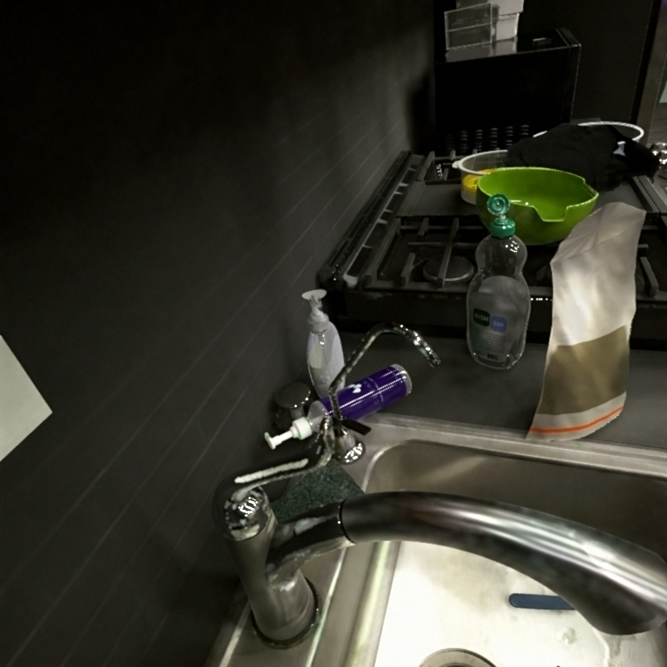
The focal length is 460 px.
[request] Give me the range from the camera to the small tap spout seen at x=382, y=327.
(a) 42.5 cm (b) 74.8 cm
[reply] a
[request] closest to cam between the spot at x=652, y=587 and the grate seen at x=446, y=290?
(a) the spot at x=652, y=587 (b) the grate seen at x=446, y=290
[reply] a
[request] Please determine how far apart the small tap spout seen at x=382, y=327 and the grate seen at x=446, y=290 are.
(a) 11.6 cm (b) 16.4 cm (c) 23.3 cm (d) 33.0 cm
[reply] d
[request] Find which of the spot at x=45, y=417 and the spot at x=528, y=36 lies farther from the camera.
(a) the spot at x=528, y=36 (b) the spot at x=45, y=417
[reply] a
